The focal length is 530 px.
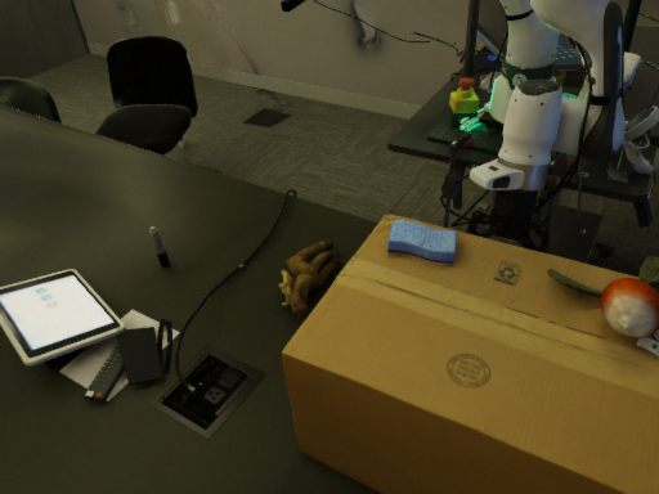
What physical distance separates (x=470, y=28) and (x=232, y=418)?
1.171 meters

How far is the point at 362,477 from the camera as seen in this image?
2.678 feet

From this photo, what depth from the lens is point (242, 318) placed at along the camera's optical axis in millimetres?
1126

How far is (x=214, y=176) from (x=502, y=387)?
1167 mm

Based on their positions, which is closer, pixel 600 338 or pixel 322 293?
pixel 600 338

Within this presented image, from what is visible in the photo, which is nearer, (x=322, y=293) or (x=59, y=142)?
(x=322, y=293)

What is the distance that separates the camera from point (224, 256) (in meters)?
1.292

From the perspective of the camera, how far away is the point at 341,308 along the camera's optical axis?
30.18 inches

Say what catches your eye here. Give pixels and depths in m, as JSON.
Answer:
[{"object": "remote control", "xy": [108, 380], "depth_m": 0.996}, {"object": "tablet", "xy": [37, 309], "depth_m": 1.087}, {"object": "brown plush animal", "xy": [301, 268], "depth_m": 1.149}, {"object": "vr controller", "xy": [636, 144], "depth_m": 1.112}, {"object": "blue block", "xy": [407, 237], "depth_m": 0.851}, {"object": "stop switch", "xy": [466, 102], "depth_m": 1.323}]

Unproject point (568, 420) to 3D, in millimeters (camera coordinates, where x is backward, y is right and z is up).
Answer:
(-606, 275, -200)

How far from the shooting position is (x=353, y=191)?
9.239ft

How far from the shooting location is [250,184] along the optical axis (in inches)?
60.84

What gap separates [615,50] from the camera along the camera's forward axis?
0.824 metres

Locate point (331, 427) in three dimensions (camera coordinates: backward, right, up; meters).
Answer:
(-0.769, 0.003, -0.265)

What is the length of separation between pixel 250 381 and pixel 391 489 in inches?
13.25

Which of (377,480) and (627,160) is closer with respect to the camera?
(377,480)

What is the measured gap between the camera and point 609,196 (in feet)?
3.722

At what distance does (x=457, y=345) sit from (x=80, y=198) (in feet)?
4.147
